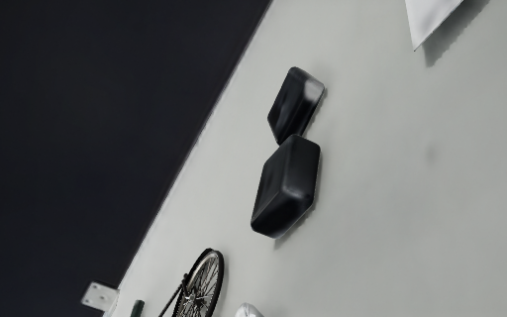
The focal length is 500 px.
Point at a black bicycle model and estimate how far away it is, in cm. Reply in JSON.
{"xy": [203, 258], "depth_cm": 34.2}
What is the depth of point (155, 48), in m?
0.514
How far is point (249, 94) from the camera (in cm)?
43.6
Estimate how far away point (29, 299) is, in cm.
70.0
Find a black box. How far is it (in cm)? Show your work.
Pixel: (289, 194)
Endpoints: (275, 238), (299, 135)
Size in pixels = sqrt((299 - 275)^2 + (238 - 135)^2) = 106 px
Actual size: about 5.1 cm
Depth = focal length * actual size / size in pixels = 500 * 5.1 / 106 = 24.1 cm
